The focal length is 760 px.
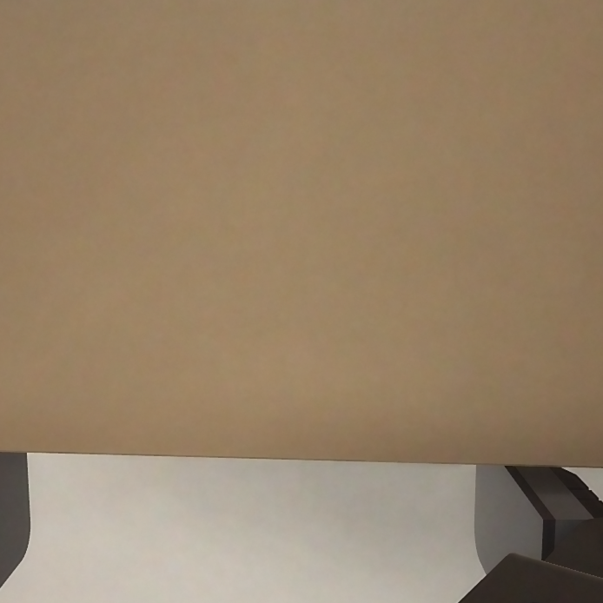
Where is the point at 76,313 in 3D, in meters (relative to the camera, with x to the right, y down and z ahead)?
(-0.033, 0.002, 0.111)

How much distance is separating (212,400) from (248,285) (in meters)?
0.017

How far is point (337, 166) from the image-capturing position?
0.105 m

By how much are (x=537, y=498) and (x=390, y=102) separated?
0.057 metres

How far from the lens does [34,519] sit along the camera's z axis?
218mm

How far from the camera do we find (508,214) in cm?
10.2

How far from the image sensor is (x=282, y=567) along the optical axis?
209mm

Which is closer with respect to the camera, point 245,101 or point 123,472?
point 245,101

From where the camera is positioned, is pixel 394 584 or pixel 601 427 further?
pixel 394 584

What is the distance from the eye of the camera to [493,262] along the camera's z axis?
10.3cm

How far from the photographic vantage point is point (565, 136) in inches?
3.97

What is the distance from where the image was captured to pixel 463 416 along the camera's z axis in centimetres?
10.3

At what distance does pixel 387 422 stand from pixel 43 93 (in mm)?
68

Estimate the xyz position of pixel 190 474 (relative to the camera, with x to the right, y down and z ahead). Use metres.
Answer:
(-0.031, 0.048, 0.212)

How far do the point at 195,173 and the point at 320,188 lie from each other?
18mm

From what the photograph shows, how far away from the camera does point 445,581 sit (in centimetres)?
20.4

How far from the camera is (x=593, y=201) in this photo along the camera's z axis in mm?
101

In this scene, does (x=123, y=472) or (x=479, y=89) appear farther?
(x=123, y=472)

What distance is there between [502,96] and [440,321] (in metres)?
0.031

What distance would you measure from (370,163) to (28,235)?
0.051 meters

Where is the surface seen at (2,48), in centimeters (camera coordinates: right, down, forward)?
(-4.3, -3.7, 11.1)
